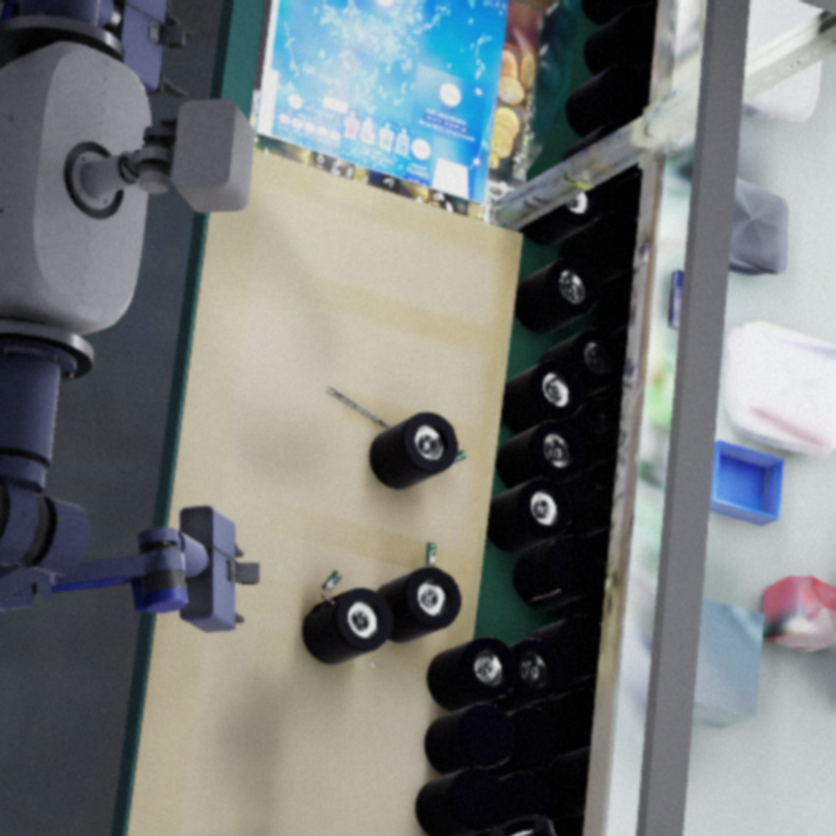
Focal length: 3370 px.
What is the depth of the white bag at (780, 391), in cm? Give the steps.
True size ≈ 16.5 cm
Edges: (780, 326), (780, 447)
Apparent size = 447 − 326 = 121 px
Depth = focal length × true size ÷ apparent size = 3370 × 16.5 ÷ 121 = 459.5 cm
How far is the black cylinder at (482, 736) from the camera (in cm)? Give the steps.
True size ≈ 13.0 cm
Edges: (426, 755), (513, 726)
Apparent size = √((513 − 426)² + (755 − 726)²) = 92 px
Depth = focal length × true size ÷ apparent size = 3370 × 13.0 ÷ 92 = 476.2 cm
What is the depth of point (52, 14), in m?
3.988
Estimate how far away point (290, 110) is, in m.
4.791
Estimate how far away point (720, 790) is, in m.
4.393
